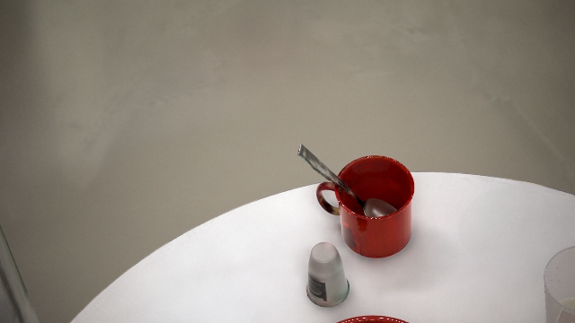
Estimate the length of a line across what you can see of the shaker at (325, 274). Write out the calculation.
Real size ≈ 4.1 cm
Opposite edges: (308, 274), (345, 274)
Apparent size = 345 - 308 = 37 px
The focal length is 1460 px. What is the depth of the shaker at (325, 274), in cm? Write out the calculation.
Depth = focal length · real size / apparent size = 1460 · 4.1 / 37 = 161.8 cm
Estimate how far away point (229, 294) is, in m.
1.59
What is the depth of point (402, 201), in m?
1.63
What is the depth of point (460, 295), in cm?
156.9
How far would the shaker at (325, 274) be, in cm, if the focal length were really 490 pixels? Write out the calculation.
Depth = focal length · real size / apparent size = 490 · 4.1 / 37 = 54.3 cm
